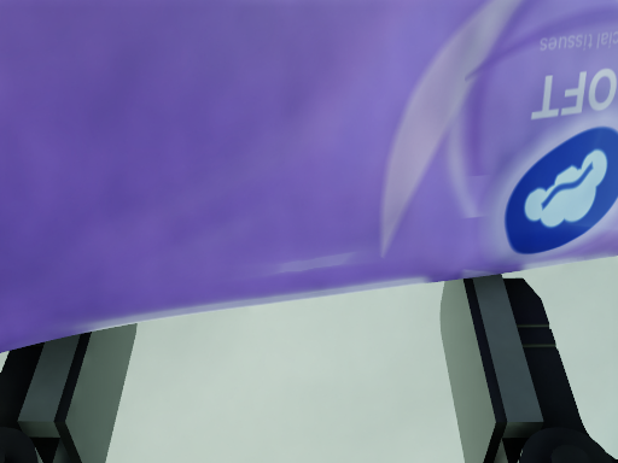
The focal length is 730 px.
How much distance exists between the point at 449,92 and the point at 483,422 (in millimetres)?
49

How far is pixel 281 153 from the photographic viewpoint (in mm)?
87

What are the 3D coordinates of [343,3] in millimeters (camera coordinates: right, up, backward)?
(4, 26, -82)

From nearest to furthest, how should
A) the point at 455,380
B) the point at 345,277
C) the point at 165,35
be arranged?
the point at 165,35 < the point at 345,277 < the point at 455,380

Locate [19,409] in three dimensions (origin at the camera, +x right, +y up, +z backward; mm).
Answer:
(-42, -26, -106)

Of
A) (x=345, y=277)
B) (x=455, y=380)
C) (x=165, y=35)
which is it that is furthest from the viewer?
(x=455, y=380)

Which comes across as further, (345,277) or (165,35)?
(345,277)

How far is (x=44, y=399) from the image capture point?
4.03 inches

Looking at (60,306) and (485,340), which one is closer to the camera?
(60,306)

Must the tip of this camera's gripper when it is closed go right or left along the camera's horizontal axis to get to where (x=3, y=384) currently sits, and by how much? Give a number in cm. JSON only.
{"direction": "left", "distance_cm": 4.2}

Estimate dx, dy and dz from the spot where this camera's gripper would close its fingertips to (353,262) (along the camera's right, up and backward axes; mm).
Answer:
(10, 6, 36)

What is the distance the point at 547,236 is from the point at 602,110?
0.79 inches

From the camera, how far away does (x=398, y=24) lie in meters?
0.086

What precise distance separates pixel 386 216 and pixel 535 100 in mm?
25

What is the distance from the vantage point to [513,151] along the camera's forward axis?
0.325 feet

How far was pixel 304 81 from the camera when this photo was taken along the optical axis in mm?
84

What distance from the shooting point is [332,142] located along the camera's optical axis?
0.088m

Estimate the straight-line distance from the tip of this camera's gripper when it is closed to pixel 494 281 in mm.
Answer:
37

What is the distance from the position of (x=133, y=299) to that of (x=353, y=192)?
1.20 inches

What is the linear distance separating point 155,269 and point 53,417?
0.030 metres

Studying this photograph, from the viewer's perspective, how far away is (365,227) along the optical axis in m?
0.095

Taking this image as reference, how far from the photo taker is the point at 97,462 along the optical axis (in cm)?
11.5

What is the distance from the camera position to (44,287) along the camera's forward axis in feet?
0.276

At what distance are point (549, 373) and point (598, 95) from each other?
42 millimetres

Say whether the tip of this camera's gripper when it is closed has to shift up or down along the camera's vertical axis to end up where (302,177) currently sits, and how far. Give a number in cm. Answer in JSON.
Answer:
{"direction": "up", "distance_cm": 1.7}

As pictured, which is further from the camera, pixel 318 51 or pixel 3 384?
pixel 3 384

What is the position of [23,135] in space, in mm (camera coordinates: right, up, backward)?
(-30, 10, -77)
